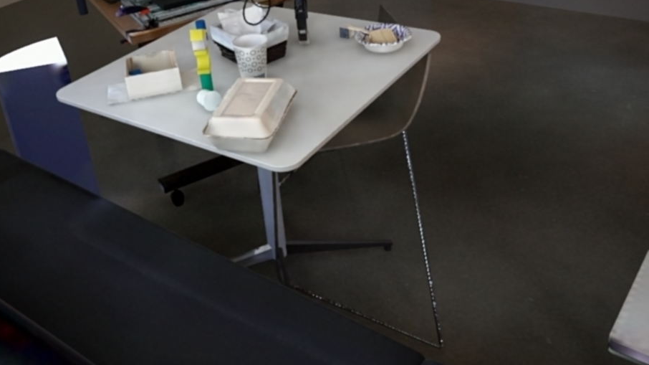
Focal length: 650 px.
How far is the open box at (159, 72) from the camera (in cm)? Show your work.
Actual size: about 13.1 cm
Edge pixels: (125, 79), (179, 69)
Size in the image = sqrt((179 - 125)^2 + (79 - 69)^2) = 55 px
Distance from the camera = focal length * actual size / size in the image = 650 * 13.1 / 55 = 154.8 cm
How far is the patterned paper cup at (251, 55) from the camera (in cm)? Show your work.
Actual size: about 7.4 cm
Edge pixels: (235, 55), (266, 55)
Size in the image = 266 - 235 = 31 px
Distance from the camera = focal length * actual size / size in the image = 650 * 7.4 / 31 = 155.2 cm
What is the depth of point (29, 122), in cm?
216.7
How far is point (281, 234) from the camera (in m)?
1.991
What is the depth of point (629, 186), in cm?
230.6
